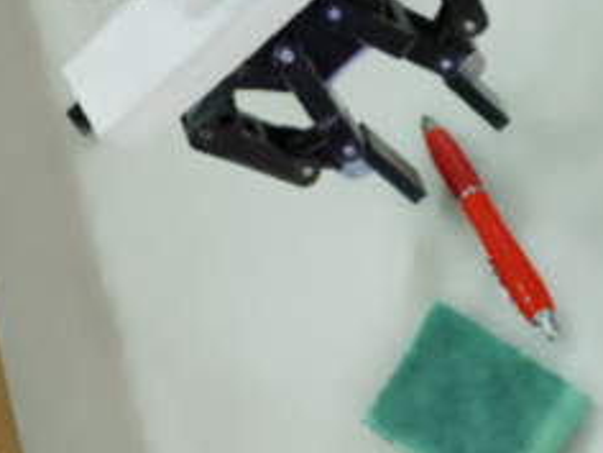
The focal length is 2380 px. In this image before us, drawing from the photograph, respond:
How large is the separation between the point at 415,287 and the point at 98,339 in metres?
0.180

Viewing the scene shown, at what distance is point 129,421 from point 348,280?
0.128 metres

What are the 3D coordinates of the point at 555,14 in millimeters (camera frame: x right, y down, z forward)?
(110, -92, 1028)

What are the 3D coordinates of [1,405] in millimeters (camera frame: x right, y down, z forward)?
(-127, 76, 1016)

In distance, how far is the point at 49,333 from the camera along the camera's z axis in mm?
1141

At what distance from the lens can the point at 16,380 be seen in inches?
44.99

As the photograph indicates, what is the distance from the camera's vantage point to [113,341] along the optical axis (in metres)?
1.113

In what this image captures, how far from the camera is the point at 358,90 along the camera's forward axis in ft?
3.547

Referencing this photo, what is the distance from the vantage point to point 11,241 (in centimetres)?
118.4

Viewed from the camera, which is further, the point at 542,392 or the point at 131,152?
the point at 542,392

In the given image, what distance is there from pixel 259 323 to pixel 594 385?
0.183 meters

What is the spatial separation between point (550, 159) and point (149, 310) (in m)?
0.217

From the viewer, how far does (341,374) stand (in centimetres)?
102.2

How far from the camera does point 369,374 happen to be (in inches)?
39.86

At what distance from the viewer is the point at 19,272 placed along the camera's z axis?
117.2 centimetres
